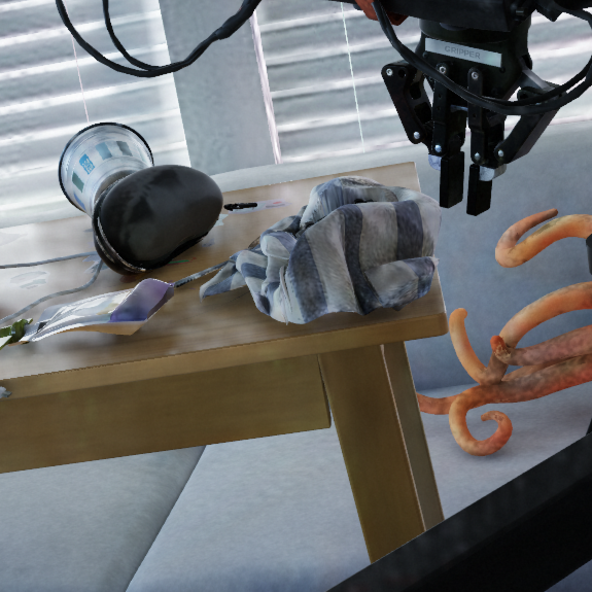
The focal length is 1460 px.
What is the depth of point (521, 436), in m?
2.060
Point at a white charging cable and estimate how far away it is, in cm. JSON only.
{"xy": [95, 276], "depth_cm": 122.8}
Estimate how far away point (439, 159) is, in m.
1.019
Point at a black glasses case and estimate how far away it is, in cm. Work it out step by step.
Pixel: (136, 224)
Opposite edges: (127, 175), (181, 253)
Apparent size = sqrt((181 - 127)**2 + (253 - 175)**2) = 95 px
Physical size ~ 8.1 cm
Depth = focal length * physical size / apparent size = 1460 * 8.1 / 95 = 124.5 cm
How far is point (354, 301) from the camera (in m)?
0.987
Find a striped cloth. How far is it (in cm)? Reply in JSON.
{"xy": [393, 273], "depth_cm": 99.3}
